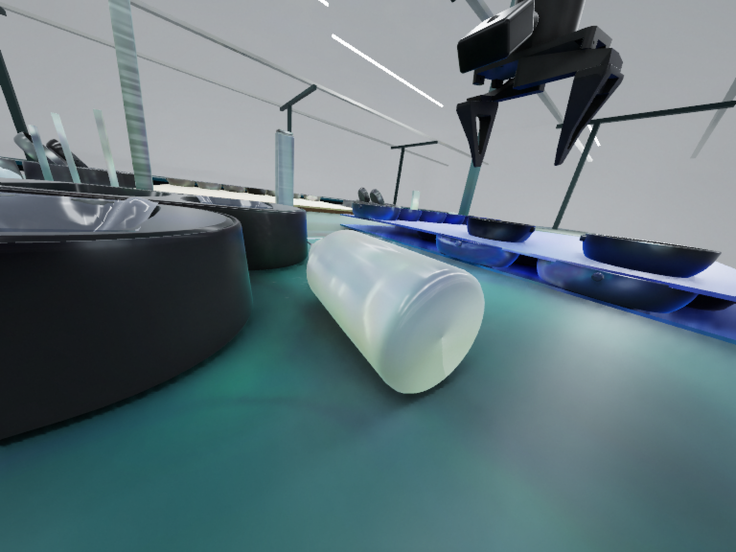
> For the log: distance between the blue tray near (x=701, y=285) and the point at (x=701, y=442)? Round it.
17 centimetres
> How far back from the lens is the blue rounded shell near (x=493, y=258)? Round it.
23 centimetres
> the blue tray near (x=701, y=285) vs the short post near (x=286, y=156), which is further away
The short post
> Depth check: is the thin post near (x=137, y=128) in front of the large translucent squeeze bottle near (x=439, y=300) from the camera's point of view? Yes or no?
No
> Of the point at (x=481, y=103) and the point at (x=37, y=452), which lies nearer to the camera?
The point at (x=37, y=452)
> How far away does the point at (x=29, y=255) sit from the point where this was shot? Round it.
4 centimetres
